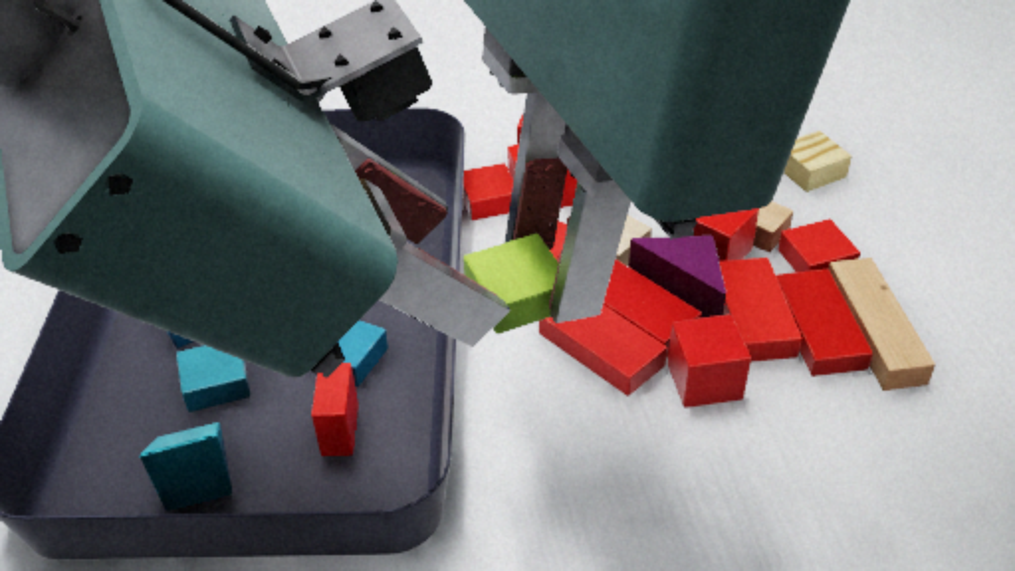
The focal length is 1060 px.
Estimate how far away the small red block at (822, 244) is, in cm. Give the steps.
Real size ≈ 3.5 cm
Edge pixels: (781, 255), (848, 238)
Size in the image = √((848 - 781)² + (255 - 238)²) = 69 px
Distance from the camera = focal length · real size / size in the image = 1060 · 3.5 / 69 = 53.8 cm
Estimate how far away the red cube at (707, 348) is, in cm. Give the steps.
Real size ≈ 4.0 cm
Edge pixels: (703, 317), (715, 404)
Size in the image = √((715 - 703)² + (404 - 317)²) = 88 px
Distance from the camera = focal length · real size / size in the image = 1060 · 4.0 / 88 = 48.2 cm
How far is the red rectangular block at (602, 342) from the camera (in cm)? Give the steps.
Real size ≈ 3.0 cm
Edge pixels: (586, 366), (621, 317)
Size in the image = √((621 - 586)² + (366 - 317)²) = 60 px
Distance from the camera = focal length · real size / size in the image = 1060 · 3.0 / 60 = 53.0 cm
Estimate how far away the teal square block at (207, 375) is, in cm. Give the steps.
Real size ≈ 3.0 cm
Edge pixels: (180, 383), (245, 366)
Size in the image = √((245 - 180)² + (383 - 366)²) = 67 px
Distance from the camera = focal length · real size / size in the image = 1060 · 3.0 / 67 = 47.5 cm
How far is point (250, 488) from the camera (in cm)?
46.1
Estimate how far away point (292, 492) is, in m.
0.458
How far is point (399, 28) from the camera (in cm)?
28.7
